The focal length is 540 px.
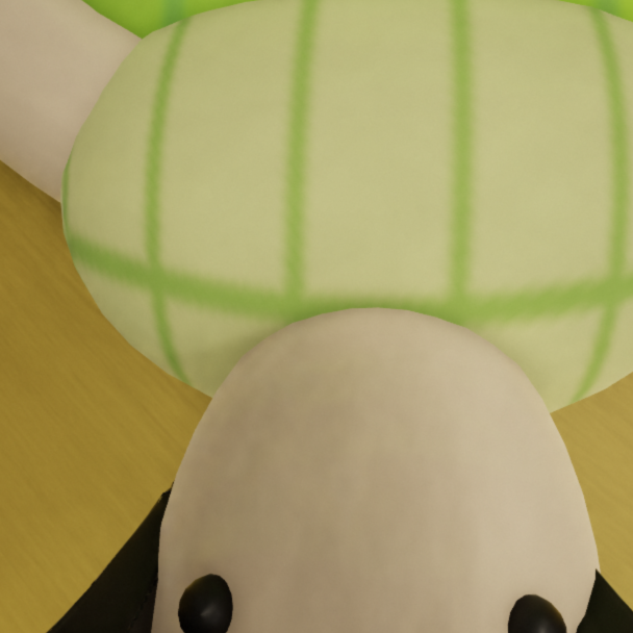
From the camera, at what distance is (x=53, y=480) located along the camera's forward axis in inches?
8.50

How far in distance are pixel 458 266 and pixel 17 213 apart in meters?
0.233

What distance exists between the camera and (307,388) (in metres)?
0.068

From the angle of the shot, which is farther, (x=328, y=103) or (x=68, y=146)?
(x=68, y=146)

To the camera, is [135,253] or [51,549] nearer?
[135,253]

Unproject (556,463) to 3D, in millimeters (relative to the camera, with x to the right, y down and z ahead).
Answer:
(31, 19, 69)

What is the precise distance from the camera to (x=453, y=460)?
0.200ft

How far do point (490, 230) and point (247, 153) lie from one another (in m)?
0.038

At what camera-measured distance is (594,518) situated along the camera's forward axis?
17.9cm

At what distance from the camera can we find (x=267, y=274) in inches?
3.18

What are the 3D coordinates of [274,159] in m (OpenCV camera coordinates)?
(-0.006, -0.023, 0.079)

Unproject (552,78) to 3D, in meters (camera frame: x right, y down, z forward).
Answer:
(0.035, -0.036, 0.077)

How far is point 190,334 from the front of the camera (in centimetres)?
9.0

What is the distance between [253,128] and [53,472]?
0.186 metres

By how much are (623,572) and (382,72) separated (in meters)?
0.179

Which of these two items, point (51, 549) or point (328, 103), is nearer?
point (328, 103)

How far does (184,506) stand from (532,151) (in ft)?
0.224

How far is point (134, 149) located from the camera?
0.291ft

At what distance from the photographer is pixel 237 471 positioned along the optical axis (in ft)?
0.217

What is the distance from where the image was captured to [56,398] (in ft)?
0.732

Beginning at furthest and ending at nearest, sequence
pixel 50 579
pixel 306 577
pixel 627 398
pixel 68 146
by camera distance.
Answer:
pixel 50 579
pixel 627 398
pixel 68 146
pixel 306 577

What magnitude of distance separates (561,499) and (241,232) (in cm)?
5.7

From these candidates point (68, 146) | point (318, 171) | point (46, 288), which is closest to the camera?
point (318, 171)
